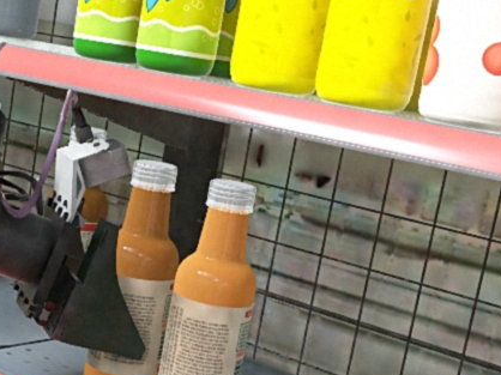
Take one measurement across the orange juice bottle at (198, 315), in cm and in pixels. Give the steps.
Actual size: about 6.4 cm
Edge pixels: (169, 310), (249, 325)
Apparent size = sqrt((249 - 169)^2 + (325 - 310)^2) = 81 px
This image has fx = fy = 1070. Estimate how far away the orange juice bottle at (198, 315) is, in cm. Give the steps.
Depth = focal length * actual size / apparent size = 1070 * 6.4 / 81 = 84.5 cm
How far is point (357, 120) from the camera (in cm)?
68.2
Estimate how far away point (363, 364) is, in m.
1.091
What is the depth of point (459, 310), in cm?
102.2
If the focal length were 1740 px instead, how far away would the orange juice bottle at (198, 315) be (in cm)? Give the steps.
Depth = focal length * actual size / apparent size = 1740 * 6.4 / 81 = 137.5 cm
